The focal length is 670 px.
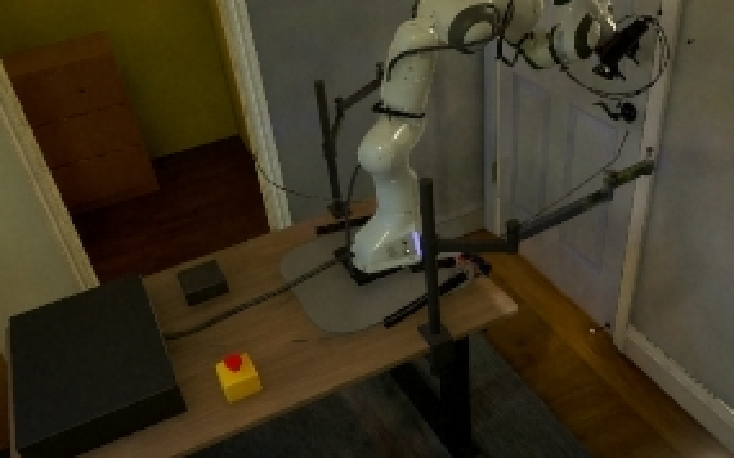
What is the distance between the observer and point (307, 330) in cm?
167.6

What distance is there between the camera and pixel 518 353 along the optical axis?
257.1 cm

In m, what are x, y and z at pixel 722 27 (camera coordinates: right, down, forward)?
(0.870, -0.495, 1.728)

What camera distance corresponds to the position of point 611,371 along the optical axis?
245.3 centimetres

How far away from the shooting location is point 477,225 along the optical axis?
3252 millimetres

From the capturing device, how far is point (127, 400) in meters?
1.416

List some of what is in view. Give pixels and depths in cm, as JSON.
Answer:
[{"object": "control box", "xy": [73, 400], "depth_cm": 143.1}, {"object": "emergency stop box", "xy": [235, 371], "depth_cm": 149.6}, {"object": "small dark grey box", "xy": [207, 276], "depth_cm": 181.9}]

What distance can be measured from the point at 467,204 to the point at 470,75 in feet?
2.034

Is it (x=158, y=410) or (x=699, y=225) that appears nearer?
(x=158, y=410)

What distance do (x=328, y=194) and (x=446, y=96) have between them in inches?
24.99

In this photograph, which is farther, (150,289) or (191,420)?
(150,289)

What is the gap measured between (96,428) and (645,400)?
180.1 centimetres

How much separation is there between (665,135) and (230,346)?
4.518 feet

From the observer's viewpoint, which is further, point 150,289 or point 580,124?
point 580,124

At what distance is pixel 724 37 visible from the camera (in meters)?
1.730

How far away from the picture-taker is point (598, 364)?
2.489 meters

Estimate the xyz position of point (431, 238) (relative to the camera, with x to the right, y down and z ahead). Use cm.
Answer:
(13.5, 2.0, 143.9)

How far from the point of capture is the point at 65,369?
1.514 m
